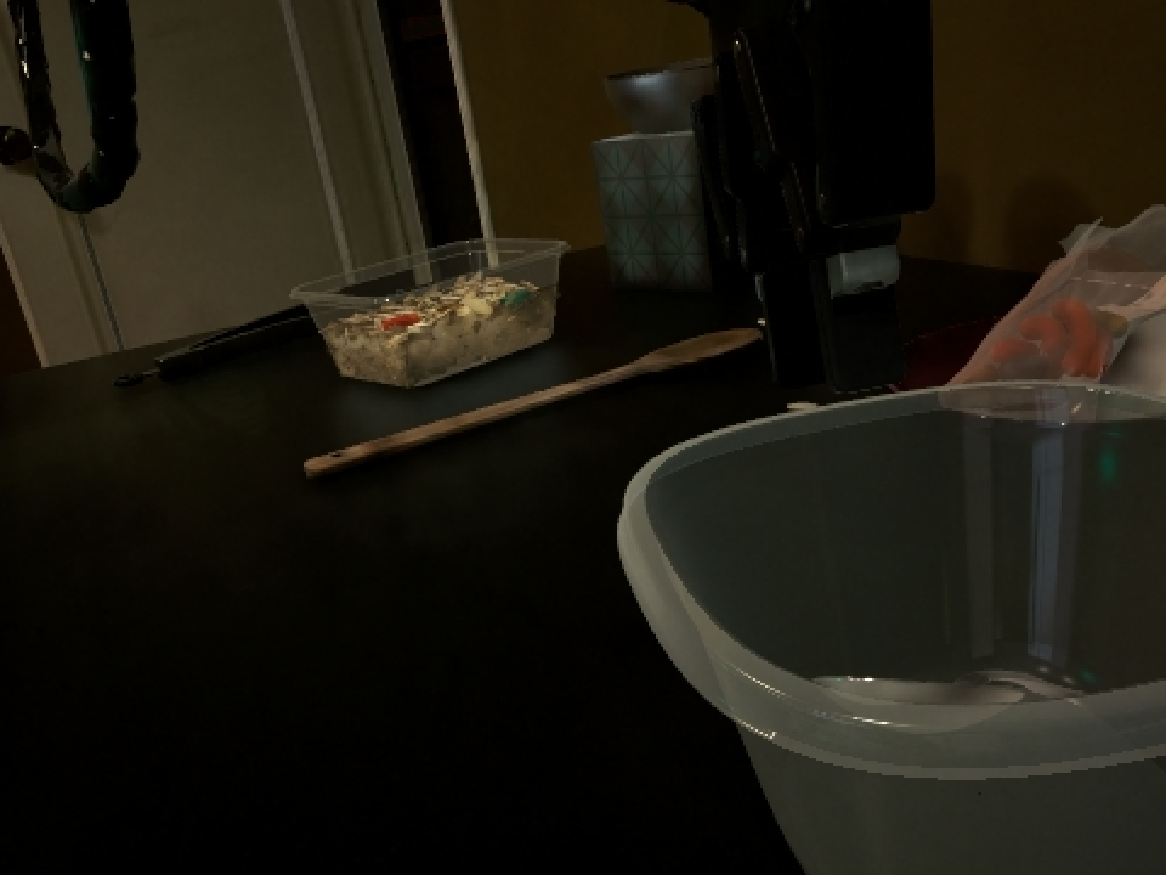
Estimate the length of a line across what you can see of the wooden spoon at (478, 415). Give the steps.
True span ~ 30.5 cm
Edge pixels: (304, 467), (761, 333)
Apparent span = sqrt((761 - 304)**2 + (467 - 333)**2) = 476 px
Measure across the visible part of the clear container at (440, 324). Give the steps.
True span ~ 17.4 cm
Edge pixels: (326, 344), (558, 280)
Apparent span = sqrt((558 - 326)**2 + (344 - 280)**2) = 241 px
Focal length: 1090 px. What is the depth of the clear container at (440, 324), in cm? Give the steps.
Distance from the camera = focal length * true span / apparent span = 1090 * 17.4 / 241 = 78.7 cm
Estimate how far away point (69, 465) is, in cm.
68.1
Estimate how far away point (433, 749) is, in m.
0.34
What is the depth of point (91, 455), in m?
0.69
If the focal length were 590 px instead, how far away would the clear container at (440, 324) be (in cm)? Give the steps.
Distance from the camera = focal length * true span / apparent span = 590 * 17.4 / 241 = 42.6 cm
